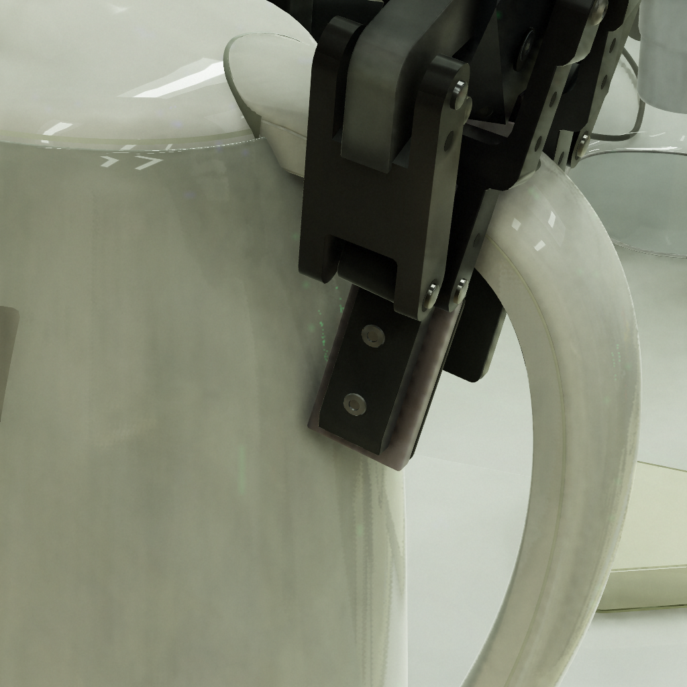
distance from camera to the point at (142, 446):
526 mm.
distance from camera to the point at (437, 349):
525 mm.
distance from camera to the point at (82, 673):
537 mm.
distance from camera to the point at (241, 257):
528 mm.
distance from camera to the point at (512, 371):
1222 mm.
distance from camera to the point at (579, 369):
525 mm.
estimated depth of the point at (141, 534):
531 mm.
